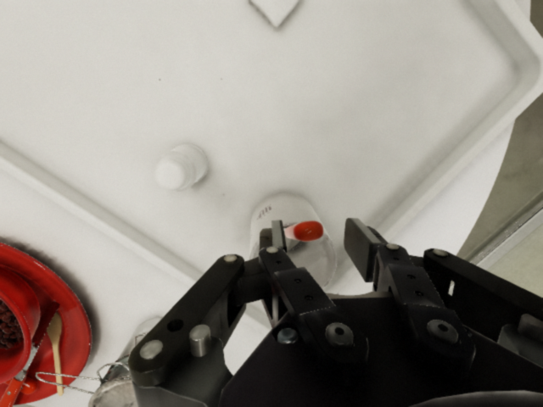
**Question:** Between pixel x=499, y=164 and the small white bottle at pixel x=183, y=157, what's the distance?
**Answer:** 37.4 centimetres

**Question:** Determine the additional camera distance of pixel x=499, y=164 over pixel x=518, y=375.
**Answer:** 26.9 centimetres

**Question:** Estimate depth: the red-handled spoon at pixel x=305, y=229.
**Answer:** 15.2 centimetres

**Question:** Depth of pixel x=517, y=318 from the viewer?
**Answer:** 8.6 centimetres

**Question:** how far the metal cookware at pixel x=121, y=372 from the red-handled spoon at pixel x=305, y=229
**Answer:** 28.2 centimetres

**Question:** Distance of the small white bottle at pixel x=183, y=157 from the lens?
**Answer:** 25.3 centimetres

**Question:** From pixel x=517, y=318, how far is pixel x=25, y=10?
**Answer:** 41.7 centimetres

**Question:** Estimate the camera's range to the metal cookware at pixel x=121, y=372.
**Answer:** 28.9 centimetres

